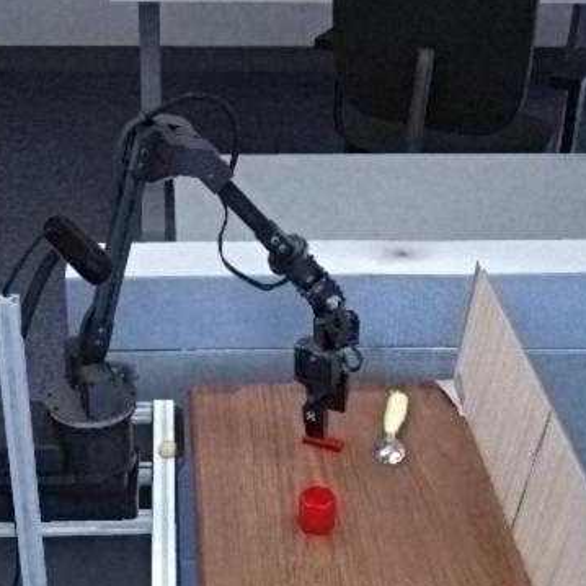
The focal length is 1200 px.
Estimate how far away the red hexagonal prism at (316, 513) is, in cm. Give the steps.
True size ≈ 5.3 cm
Opposite edges: (315, 535), (318, 486)
Size in the image = sqrt((318 - 315)^2 + (535 - 486)^2) = 49 px
Depth = focal length * true size / size in the image = 1200 * 5.3 / 49 = 129.8 cm
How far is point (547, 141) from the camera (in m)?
2.95
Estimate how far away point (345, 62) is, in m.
2.77
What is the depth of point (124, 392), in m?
1.29
